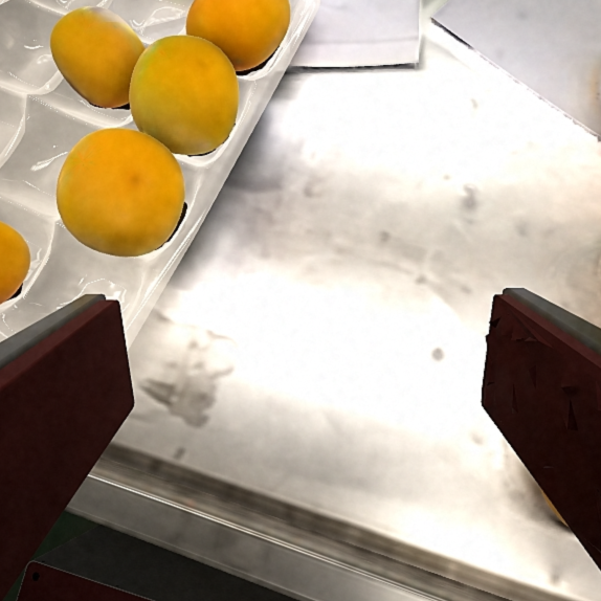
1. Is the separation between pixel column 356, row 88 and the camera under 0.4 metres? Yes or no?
yes
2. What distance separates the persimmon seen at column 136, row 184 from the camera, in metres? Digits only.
0.161
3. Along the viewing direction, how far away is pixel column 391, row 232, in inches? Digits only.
7.5
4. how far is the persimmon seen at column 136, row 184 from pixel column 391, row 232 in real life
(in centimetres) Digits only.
10.9
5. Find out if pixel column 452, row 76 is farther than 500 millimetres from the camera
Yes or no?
no
